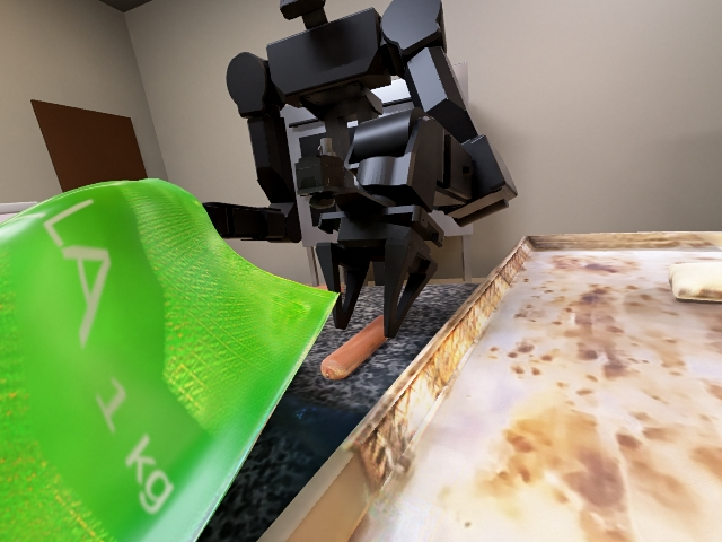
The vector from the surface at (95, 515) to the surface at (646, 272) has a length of 20 inches.
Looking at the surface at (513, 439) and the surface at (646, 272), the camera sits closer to the surface at (513, 439).
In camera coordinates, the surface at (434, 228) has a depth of 10 inches.
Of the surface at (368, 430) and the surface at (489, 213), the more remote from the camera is the surface at (489, 213).
